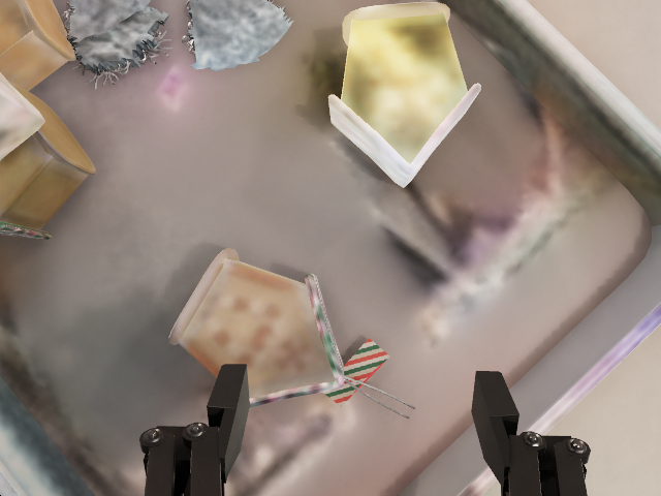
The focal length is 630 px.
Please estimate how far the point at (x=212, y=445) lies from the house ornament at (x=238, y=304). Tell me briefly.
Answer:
My estimate is 137 mm.
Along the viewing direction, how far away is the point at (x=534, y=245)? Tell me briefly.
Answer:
Estimated at 328 mm.
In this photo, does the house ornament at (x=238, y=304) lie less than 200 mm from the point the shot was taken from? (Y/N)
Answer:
N
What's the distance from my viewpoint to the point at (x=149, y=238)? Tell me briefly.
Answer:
I'd say 335 mm.
